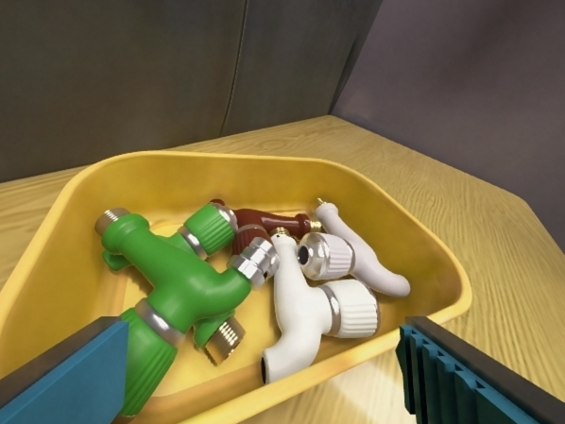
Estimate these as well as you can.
- Distance-wise, which is closer to the fingertips: the white faucet at pixel (333, 304) or the green faucet at pixel (178, 291)?
= green faucet
- What translation of the gripper, in its own frame, lands the fingertips on the spot at pixel (86, 56) in meters? Use signs: + is left and down and forward.
= 0.152, -0.174, 0.102
- Lateral shift needed to align the end effector with the spot at pixel (51, 228) in meters? Positive means left.
= 0.096
- how far is the spot at pixel (51, 228) off the gripper line vertically in the hand cam
Answer in meters. Count down as positive.
= -0.033
